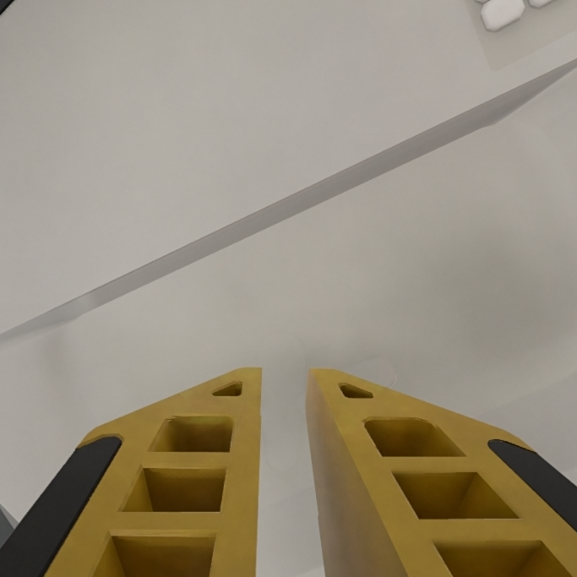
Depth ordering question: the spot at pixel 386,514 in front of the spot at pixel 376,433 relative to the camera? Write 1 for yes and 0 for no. 1
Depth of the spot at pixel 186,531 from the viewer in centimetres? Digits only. 4.2
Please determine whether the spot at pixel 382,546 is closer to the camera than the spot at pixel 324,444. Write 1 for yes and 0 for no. 1
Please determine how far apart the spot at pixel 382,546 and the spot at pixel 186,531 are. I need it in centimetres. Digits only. 2.1
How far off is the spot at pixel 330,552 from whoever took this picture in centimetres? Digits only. 7.1
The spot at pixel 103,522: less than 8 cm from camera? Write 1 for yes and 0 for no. 1
